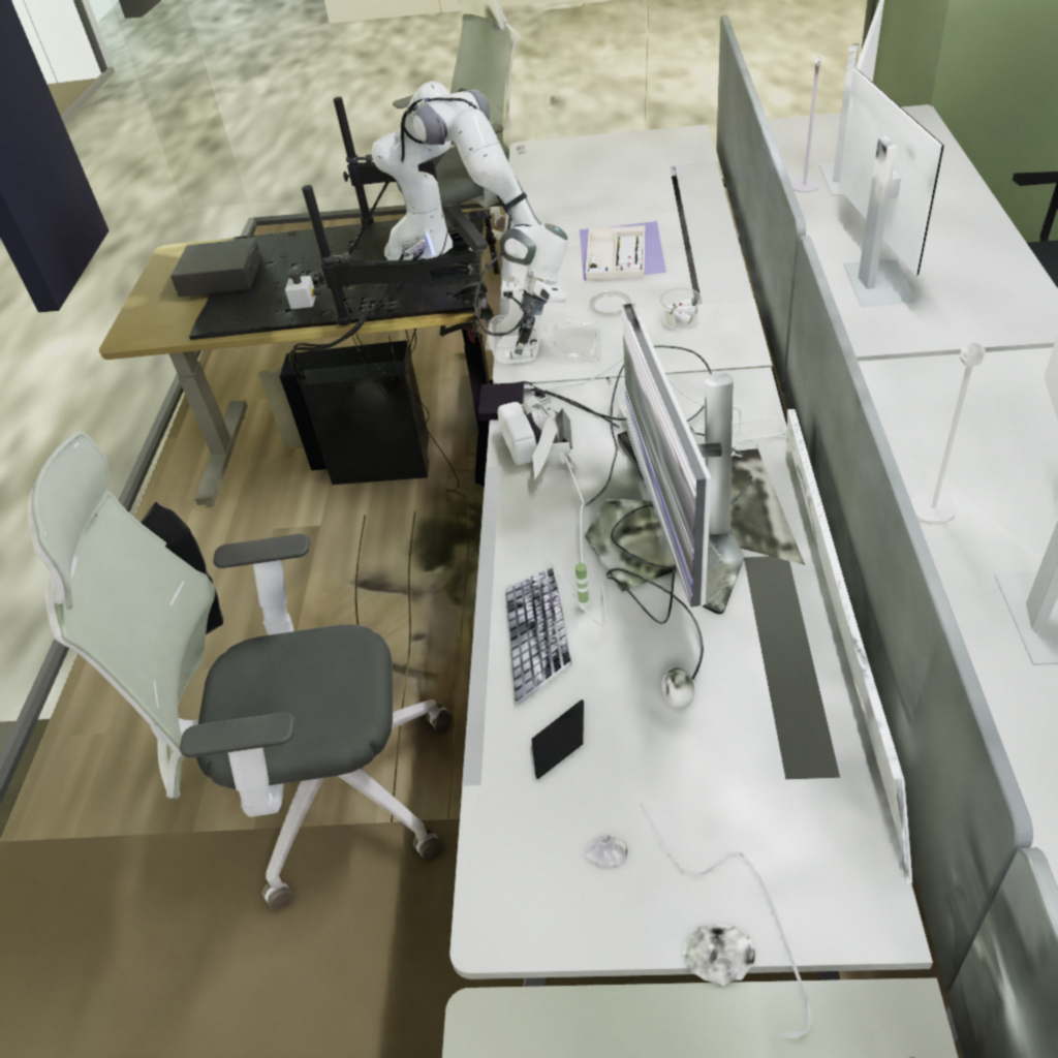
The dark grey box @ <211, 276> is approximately 28 cm in width.
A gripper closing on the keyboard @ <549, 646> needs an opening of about 12 cm.
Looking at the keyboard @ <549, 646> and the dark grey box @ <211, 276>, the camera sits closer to the keyboard.
